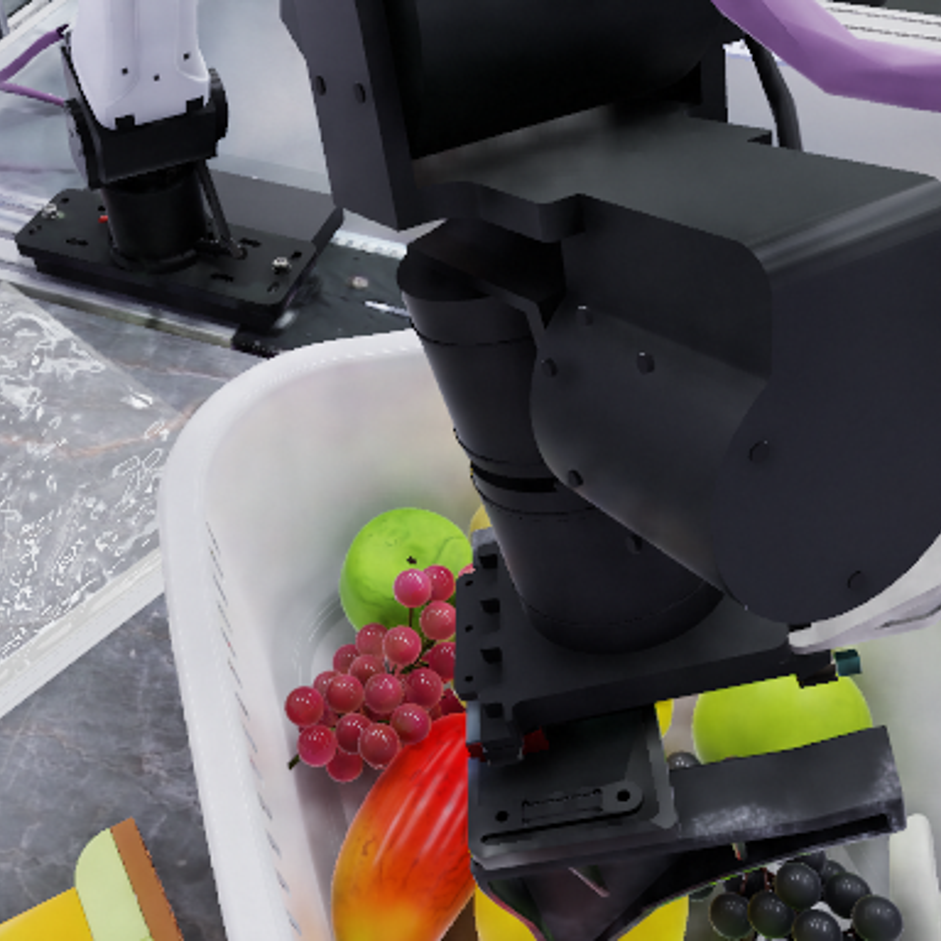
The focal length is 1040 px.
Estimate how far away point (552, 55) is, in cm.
19.2
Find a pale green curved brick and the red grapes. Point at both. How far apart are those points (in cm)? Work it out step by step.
Pale green curved brick: pixel (96, 873), depth ≈ 40.7 cm
Red grapes: pixel (366, 729), depth ≈ 41.5 cm
Difference in the image plane ≈ 11.9 cm
Depth difference = 41.5 − 40.7 = 0.8 cm
Straight-line distance = √(difference in the image plane² + depth difference²) = √(11.9² + 0.8²) = 11.9 cm
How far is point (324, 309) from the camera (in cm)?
68.2
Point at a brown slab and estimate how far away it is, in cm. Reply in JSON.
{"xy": [155, 910], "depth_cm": 39.7}
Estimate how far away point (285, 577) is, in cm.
48.9
